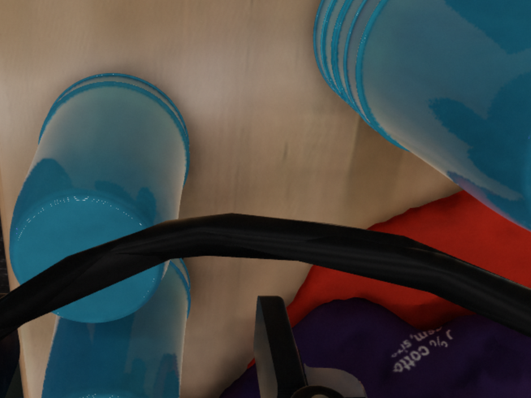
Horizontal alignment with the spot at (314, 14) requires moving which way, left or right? Right
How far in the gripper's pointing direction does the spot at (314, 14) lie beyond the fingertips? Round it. 15 centimeters
